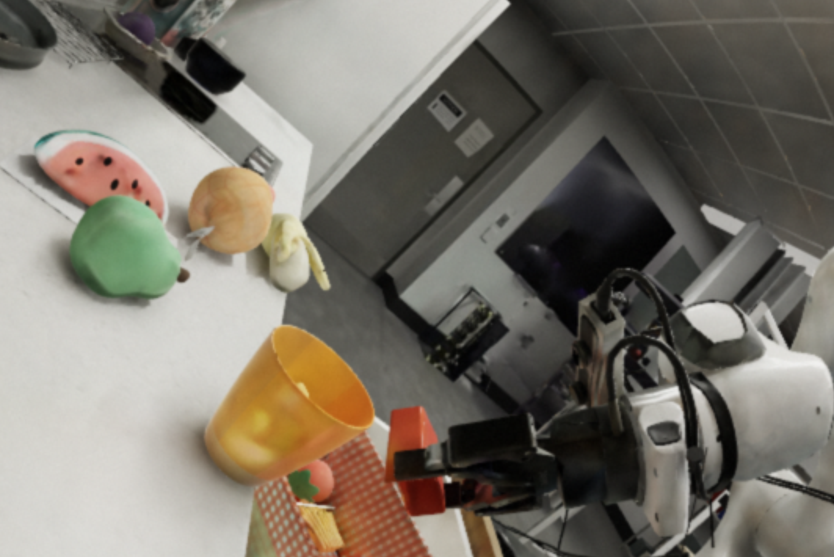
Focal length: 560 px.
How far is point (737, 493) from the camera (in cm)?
61.9
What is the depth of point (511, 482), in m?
0.374
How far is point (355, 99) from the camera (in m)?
1.834
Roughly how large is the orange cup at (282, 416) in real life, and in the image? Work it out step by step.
Physical span ≈ 10.3 cm
Endpoints: (225, 474), (341, 358)
Apparent span = sqrt((341 - 225)^2 + (474 - 358)^2) = 164 px
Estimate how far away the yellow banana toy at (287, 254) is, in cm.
63.3
